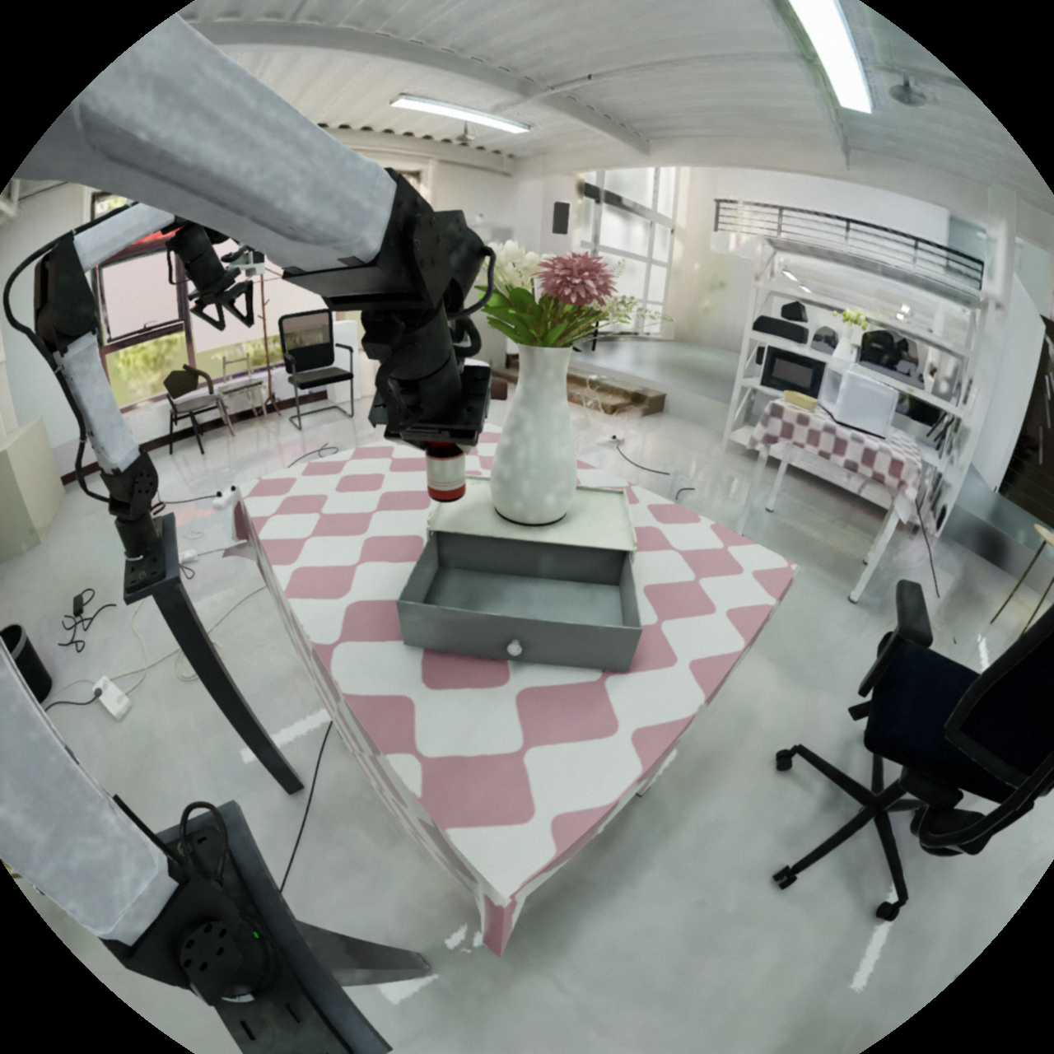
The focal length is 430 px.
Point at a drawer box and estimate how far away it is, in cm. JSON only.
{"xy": [472, 581], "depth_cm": 50.9}
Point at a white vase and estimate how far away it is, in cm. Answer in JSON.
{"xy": [539, 455], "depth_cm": 45.5}
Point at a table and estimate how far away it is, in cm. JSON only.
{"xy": [880, 460], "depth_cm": 142.4}
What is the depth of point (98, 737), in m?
0.798
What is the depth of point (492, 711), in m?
0.362
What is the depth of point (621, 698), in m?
0.381
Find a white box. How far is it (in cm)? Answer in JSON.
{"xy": [843, 398], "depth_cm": 153.4}
